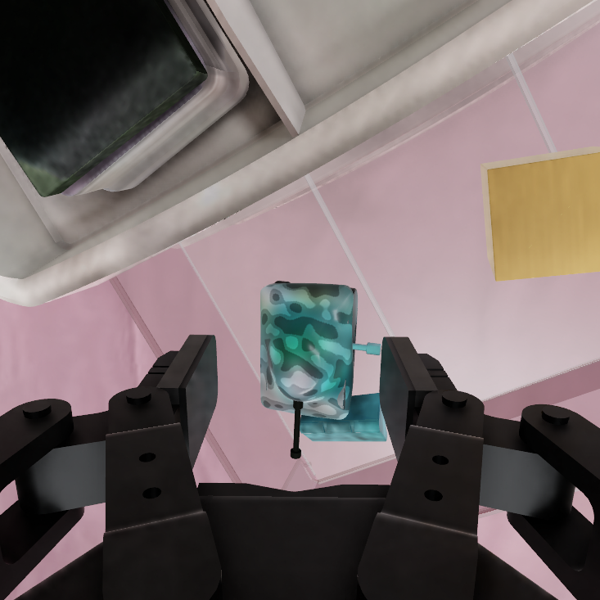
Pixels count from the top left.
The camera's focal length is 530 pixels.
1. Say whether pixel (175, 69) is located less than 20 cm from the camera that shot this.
yep
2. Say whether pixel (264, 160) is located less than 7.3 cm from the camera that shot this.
nope
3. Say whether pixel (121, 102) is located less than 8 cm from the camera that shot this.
nope
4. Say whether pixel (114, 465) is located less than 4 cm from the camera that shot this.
nope
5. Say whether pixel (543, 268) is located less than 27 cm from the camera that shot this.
yep
